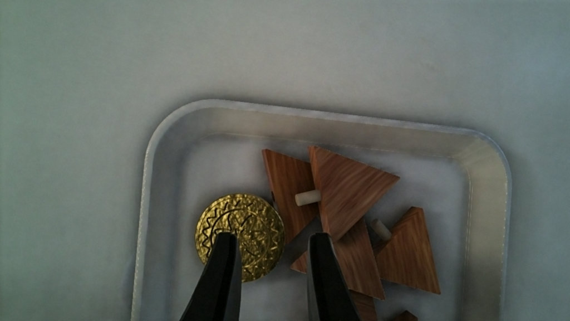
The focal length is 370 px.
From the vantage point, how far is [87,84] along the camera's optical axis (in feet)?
0.511

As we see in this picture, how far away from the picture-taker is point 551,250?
21.3cm

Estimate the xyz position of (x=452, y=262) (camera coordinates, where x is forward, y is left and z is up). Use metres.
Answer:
(0.194, -0.088, -0.053)

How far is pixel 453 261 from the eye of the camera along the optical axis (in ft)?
0.636

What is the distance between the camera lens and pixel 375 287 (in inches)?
6.32

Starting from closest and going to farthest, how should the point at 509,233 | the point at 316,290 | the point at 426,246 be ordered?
the point at 316,290 → the point at 426,246 → the point at 509,233

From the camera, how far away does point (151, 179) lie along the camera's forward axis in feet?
0.474

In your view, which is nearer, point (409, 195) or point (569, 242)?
point (409, 195)

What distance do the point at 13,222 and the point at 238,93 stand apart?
10.7 centimetres

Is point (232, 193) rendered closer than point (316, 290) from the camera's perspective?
No

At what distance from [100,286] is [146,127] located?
7.0 centimetres

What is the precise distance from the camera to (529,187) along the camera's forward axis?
209mm

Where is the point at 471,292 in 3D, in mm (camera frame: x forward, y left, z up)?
(191, -97, -69)

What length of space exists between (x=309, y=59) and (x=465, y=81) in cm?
8.9

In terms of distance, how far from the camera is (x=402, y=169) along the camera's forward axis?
187 mm

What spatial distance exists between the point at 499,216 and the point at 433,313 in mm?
60

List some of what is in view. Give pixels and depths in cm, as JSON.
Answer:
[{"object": "wooden triangle block", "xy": [394, 263], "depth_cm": 17.5}]

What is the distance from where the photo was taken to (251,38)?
17.2 centimetres
